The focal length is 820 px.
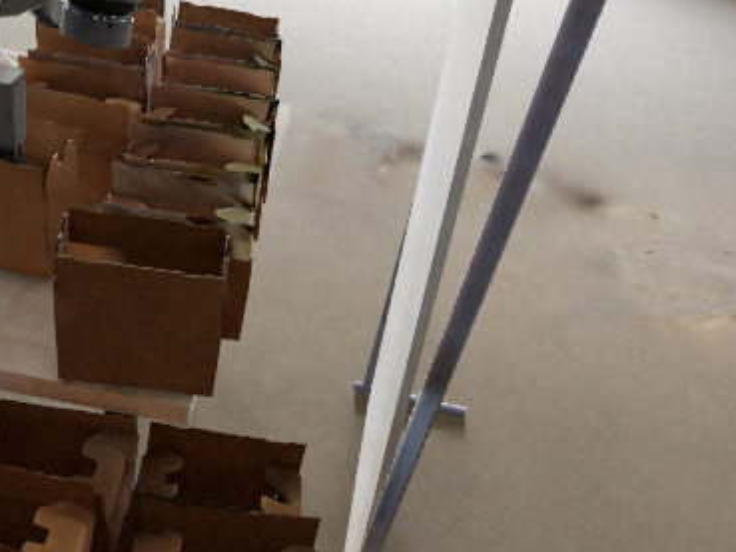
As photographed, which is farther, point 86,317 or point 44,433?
point 44,433

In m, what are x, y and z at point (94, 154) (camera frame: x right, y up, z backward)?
(-0.412, 0.183, -1.202)

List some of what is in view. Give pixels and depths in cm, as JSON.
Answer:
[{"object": "finished box", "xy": [250, 475], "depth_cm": 112.3}]

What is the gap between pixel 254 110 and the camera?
1.246 meters

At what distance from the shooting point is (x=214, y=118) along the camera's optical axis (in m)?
1.252

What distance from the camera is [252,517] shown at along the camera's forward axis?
38.32 inches

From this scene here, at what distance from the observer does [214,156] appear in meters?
1.168

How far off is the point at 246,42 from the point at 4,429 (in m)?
0.756

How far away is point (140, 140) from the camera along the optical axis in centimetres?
114.9

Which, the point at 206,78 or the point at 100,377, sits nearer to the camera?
the point at 100,377

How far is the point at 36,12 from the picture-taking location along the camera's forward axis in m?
0.767

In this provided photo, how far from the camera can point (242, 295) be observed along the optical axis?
1050mm

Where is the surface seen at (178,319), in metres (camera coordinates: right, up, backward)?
(-0.219, -0.050, -0.928)

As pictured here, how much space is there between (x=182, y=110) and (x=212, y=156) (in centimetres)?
12.6

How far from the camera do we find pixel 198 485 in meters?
1.121

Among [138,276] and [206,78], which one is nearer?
[138,276]

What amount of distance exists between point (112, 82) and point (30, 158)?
19.9 centimetres

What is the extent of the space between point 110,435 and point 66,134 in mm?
418
